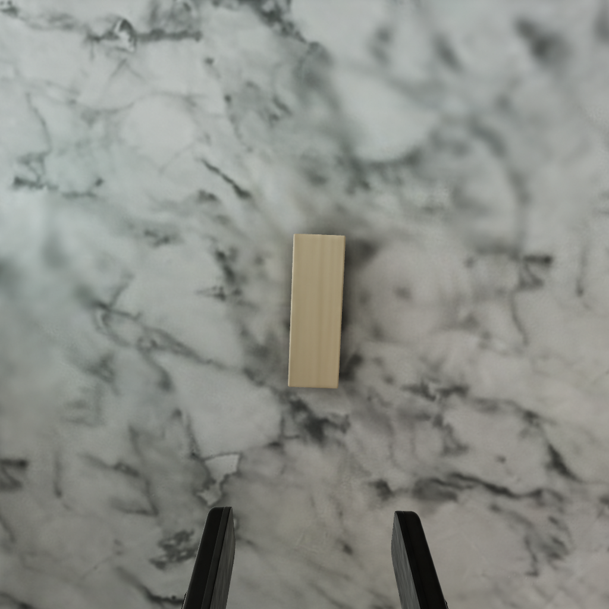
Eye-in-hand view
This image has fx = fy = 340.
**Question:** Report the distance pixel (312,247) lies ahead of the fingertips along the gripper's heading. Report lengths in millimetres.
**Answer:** Roughly 88 mm.

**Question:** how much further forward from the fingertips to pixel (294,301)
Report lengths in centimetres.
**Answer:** Roughly 8.1 cm.

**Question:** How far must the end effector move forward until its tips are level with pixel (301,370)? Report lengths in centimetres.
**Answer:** Roughly 7.1 cm.

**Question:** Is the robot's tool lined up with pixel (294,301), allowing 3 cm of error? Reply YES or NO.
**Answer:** NO.

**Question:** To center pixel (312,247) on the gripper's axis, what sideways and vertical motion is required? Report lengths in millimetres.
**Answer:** 2 mm to the right, then 67 mm up.

